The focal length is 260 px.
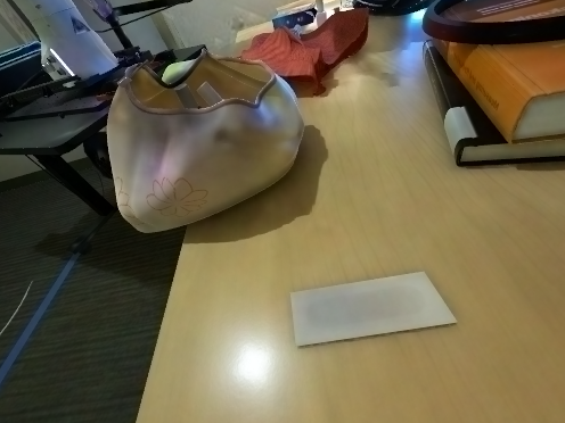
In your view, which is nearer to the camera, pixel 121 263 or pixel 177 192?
pixel 177 192

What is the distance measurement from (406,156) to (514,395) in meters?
0.20

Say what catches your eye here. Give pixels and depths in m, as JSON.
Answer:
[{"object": "coral red towel", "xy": [336, 42], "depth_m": 0.491}, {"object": "pearly white container", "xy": [227, 139], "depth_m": 0.200}, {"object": "white rectangular strip", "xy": [395, 308], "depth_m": 0.161}, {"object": "black book", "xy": [459, 124], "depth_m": 0.233}]

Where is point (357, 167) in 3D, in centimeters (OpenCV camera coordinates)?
(7.9, -4.6, 26.7)

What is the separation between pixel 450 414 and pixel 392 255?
9.4 centimetres

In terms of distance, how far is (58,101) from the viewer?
0.77 m

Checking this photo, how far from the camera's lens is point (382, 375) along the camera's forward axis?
14.2 centimetres

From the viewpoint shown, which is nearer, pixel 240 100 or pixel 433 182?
pixel 240 100

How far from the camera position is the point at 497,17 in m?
0.27

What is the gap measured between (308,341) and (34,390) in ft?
4.67

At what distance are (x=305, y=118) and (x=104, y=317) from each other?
1294 mm

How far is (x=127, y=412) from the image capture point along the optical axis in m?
0.87

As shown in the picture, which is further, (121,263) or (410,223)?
(121,263)

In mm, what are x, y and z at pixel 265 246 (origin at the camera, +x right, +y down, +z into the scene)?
(-14, 31, 228)

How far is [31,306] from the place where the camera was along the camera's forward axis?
52.32 inches

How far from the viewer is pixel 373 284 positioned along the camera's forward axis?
0.577 feet

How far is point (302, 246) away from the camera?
217mm

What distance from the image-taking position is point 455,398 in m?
0.13
